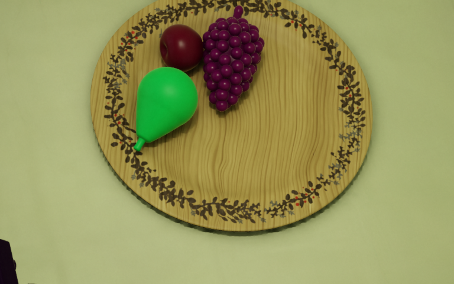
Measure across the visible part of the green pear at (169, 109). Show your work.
Real size ≈ 6.3 cm
Endpoints: (136, 108), (195, 111)
Size in pixels = √((195 − 136)² + (111 − 108)²) = 59 px
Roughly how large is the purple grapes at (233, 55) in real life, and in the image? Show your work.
Real size ≈ 7.7 cm
Endpoints: (203, 78), (259, 36)
Size in pixels = √((259 − 203)² + (78 − 36)²) = 70 px
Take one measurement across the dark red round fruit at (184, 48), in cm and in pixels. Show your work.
Real size ≈ 4.9 cm
Endpoints: (159, 48), (203, 48)
Size in pixels = 203 − 159 = 44 px
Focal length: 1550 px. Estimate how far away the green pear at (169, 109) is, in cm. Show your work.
Depth = focal length × real size ÷ size in pixels = 1550 × 6.3 ÷ 59 = 165.5 cm
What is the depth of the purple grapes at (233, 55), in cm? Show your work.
Depth = focal length × real size ÷ size in pixels = 1550 × 7.7 ÷ 70 = 170.5 cm
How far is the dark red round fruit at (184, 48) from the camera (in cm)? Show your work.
Depth = focal length × real size ÷ size in pixels = 1550 × 4.9 ÷ 44 = 172.6 cm
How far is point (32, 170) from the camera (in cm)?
165.4
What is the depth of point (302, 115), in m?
1.721
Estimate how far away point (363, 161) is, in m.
1.706
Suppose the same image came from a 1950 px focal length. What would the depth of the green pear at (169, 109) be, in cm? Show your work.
Depth = focal length × real size ÷ size in pixels = 1950 × 6.3 ÷ 59 = 208.2 cm
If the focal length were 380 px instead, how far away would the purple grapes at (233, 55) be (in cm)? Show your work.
Depth = focal length × real size ÷ size in pixels = 380 × 7.7 ÷ 70 = 41.8 cm
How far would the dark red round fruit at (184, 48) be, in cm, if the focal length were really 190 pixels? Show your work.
Depth = focal length × real size ÷ size in pixels = 190 × 4.9 ÷ 44 = 21.2 cm
